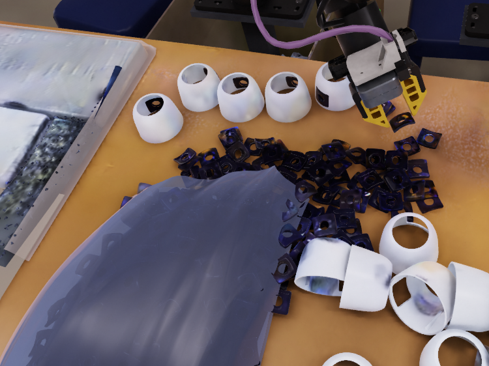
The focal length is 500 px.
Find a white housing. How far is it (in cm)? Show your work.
Position in the image: (193, 101)
Edges: (199, 63), (199, 111)
Apparent size = 111 − 63 = 48 px
Actual size ≈ 7.4 cm
Distance from the camera = focal length × actual size ÷ apparent size = 500 × 7.4 ÷ 48 = 77.1 cm
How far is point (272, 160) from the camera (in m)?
0.664
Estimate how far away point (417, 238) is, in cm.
59.3
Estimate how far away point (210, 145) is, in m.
0.715
